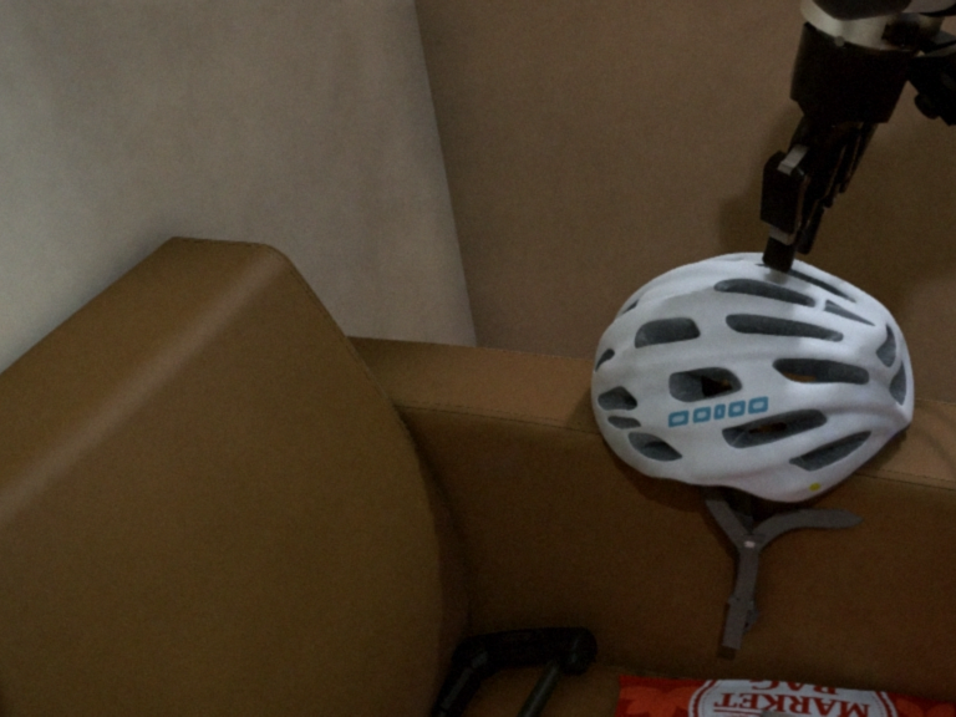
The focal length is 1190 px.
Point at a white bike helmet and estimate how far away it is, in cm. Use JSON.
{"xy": [684, 334], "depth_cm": 88.2}
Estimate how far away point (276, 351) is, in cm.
93.0
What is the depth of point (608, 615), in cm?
107.5
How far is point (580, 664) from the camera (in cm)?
105.2
